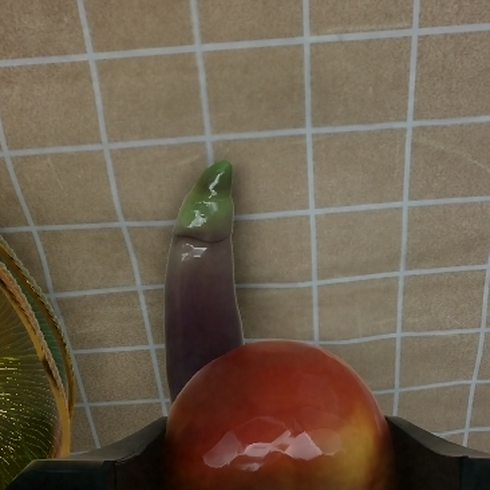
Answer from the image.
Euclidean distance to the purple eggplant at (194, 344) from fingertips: 6.4 centimeters.
